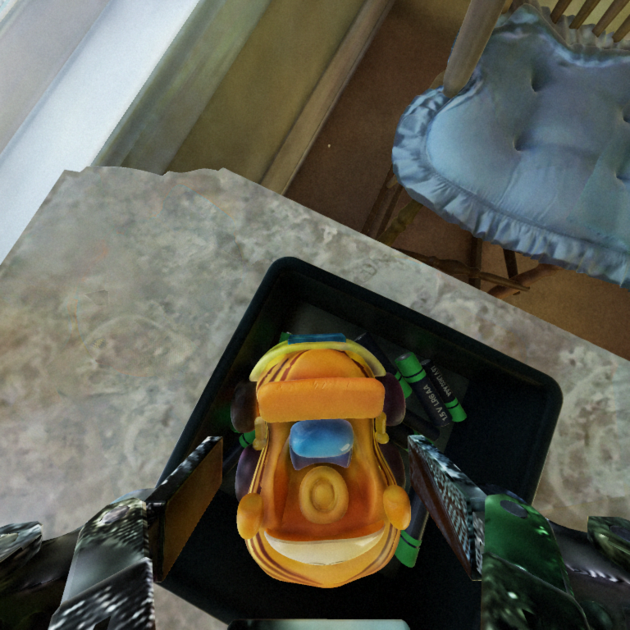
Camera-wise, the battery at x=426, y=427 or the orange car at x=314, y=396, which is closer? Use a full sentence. In the depth comparison of the battery at x=426, y=427 and the orange car at x=314, y=396, the closer one is the orange car.
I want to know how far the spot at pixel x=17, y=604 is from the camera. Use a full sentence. The scene depth at the spot at pixel x=17, y=604 is 4 cm.
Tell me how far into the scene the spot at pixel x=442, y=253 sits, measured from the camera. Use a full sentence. The picture puts the spot at pixel x=442, y=253 at a depth of 77 cm.
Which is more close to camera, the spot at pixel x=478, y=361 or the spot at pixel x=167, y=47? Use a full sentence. From the camera's viewpoint, the closer of the spot at pixel x=478, y=361 and the spot at pixel x=167, y=47 is the spot at pixel x=478, y=361.
